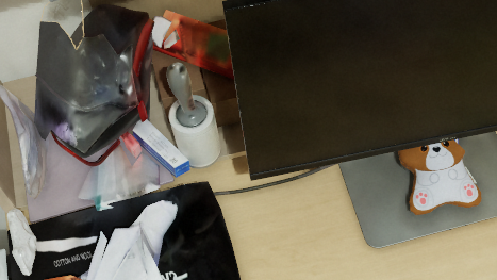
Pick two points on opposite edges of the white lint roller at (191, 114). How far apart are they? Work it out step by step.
True size ≈ 6.5 cm
Edges: (169, 120), (213, 109)
Size in the image = √((213 - 169)² + (120 - 109)²) = 45 px
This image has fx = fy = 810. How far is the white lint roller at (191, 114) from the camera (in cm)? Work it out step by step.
Depth = focal length × true size / size in the image = 810 × 6.5 / 45 = 117.0 cm
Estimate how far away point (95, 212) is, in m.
1.205
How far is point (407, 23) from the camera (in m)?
0.841
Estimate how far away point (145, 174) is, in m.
1.241
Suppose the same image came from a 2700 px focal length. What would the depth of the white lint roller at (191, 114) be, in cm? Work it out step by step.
Depth = focal length × true size / size in the image = 2700 × 6.5 / 45 = 390.0 cm
